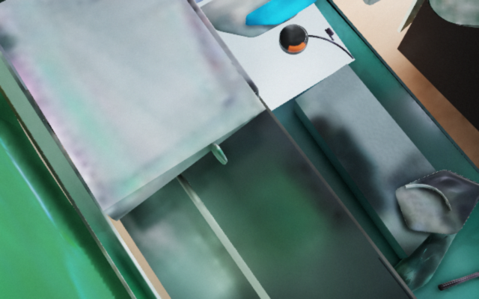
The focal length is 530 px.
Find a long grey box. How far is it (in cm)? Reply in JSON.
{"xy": [343, 134], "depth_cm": 101.4}
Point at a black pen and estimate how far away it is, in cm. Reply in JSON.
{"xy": [455, 282], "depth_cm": 98.4}
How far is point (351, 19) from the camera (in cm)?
195.5
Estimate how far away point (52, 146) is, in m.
0.692
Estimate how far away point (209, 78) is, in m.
0.687
